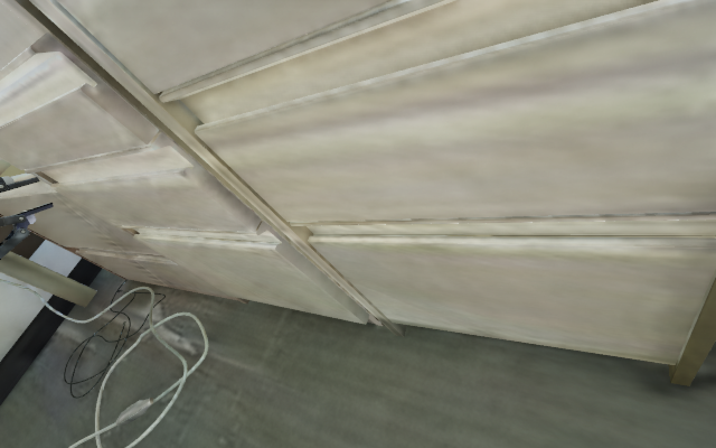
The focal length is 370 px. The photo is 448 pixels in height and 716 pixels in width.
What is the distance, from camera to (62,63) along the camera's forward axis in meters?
0.30

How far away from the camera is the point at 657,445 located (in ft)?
1.46

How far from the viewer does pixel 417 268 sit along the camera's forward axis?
42.4 cm

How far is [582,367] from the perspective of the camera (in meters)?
0.53

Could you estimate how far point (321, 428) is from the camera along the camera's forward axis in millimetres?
649

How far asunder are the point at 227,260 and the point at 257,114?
1.238ft

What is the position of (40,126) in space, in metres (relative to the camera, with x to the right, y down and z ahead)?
(-0.337, -0.104, 0.391)

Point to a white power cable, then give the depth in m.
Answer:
(142, 407), 0.855 m

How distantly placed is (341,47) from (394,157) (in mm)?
85

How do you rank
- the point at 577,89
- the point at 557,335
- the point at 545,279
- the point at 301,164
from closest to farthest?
the point at 577,89 < the point at 301,164 < the point at 545,279 < the point at 557,335

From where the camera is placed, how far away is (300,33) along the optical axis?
0.21 m

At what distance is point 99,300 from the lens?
1.29m

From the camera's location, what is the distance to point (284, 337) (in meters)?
0.81

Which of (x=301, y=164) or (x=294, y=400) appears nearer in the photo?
(x=301, y=164)

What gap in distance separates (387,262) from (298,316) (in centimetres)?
45.4

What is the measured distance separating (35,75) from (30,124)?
94mm

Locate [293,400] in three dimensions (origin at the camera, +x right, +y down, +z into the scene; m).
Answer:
(-0.124, 0.339, 0.707)

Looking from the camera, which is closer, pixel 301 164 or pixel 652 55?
pixel 652 55
